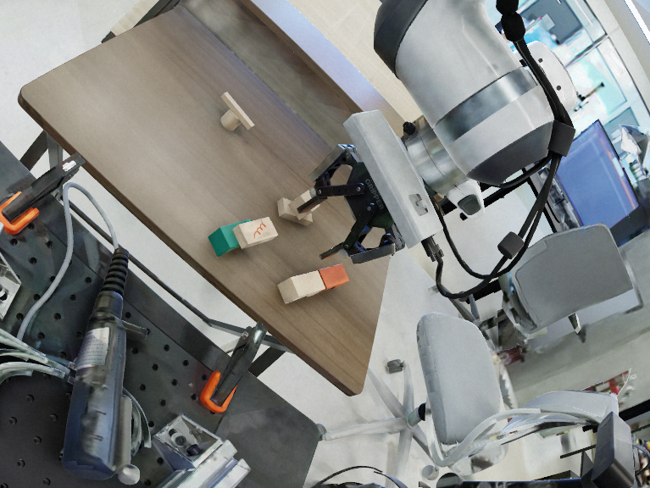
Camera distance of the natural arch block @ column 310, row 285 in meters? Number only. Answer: 0.64
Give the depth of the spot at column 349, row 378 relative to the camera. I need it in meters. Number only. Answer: 0.66
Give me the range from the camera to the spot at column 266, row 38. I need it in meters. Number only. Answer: 0.83
